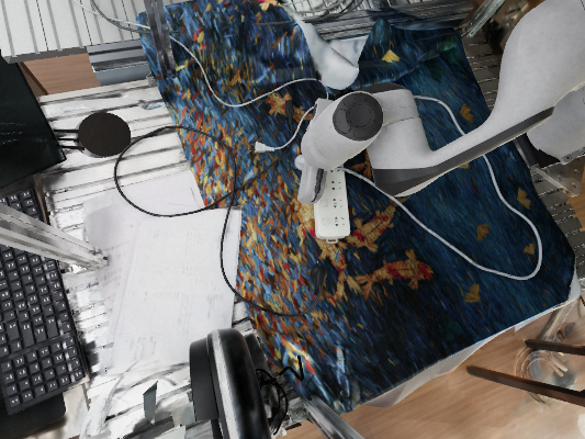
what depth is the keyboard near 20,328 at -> 611 mm
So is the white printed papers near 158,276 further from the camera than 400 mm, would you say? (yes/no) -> yes
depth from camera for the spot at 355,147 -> 499 mm
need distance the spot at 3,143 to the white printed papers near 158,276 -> 388 mm
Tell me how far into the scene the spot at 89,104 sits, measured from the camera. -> 746 mm
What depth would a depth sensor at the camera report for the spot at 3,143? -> 662 mm
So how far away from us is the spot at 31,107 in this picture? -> 703 mm
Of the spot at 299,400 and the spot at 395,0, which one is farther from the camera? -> the spot at 395,0
